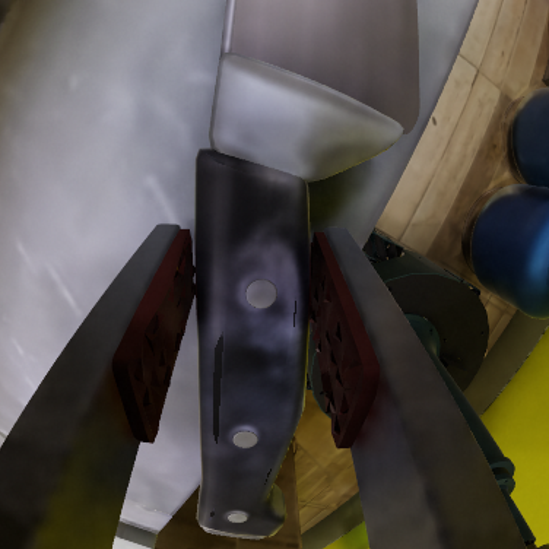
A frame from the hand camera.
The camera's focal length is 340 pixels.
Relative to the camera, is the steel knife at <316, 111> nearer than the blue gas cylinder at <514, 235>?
Yep.
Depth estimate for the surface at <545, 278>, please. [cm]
64 centimetres.
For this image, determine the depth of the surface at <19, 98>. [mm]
72 millimetres.
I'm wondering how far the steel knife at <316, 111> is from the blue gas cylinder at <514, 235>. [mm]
861 millimetres.
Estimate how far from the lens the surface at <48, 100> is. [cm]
7 centimetres.
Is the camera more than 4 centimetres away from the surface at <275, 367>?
Yep.
